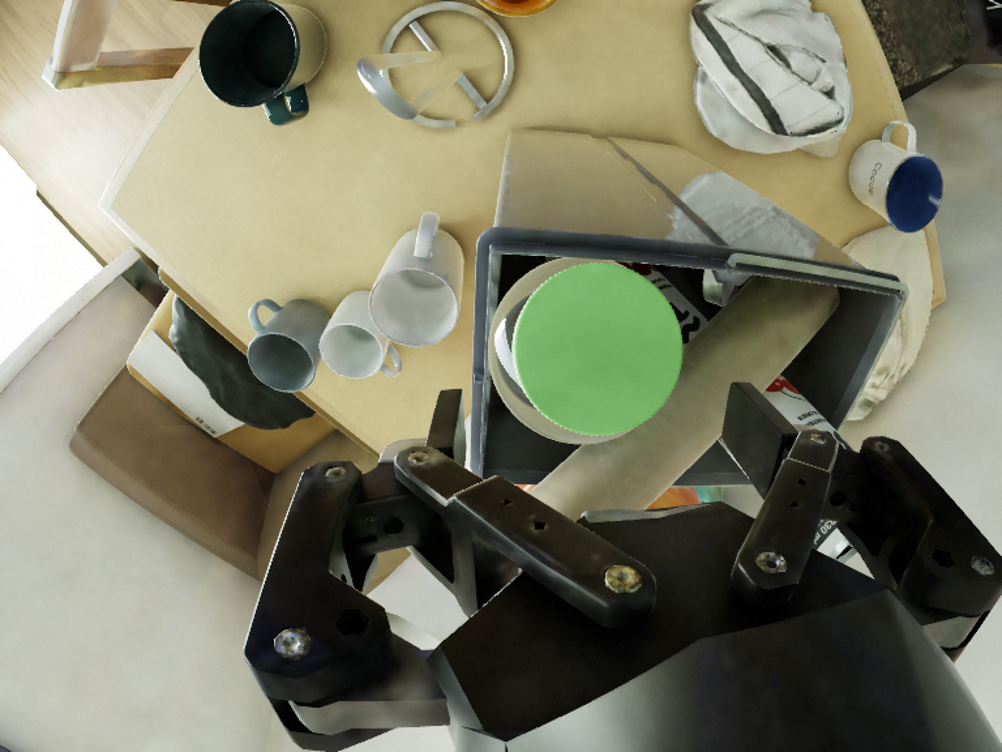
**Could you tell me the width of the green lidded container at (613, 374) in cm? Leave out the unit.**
5.8

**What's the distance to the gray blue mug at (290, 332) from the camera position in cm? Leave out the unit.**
54.6

